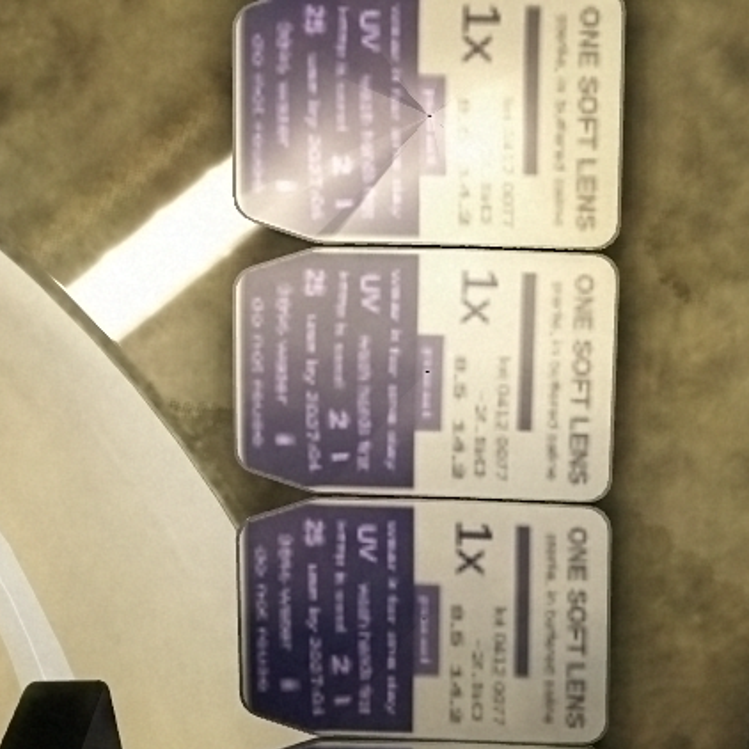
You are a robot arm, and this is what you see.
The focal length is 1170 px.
Question: Tell me how much farther the gripper must advance to line up with the blister strip seen at (329,584). I need it in centimeters. Answer in JSON.
Answer: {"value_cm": 2.3}

Question: For the blister strip seen at (329,584), what's the left/right correction for the gripper (centimeters)? Answer in JSON. Positive means right.
Answer: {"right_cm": -1.3}

Question: Along the approach axis only, how far from the fingertips to the spot at pixel (32,595) (centimeters)? Answer in JSON.
Answer: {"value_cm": 12.2}

Question: How far must the arm move sideways so the gripper is aligned with the spot at pixel (32,595) (centimeters)? Answer in JSON. Positive means right.
Answer: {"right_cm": -9.7}

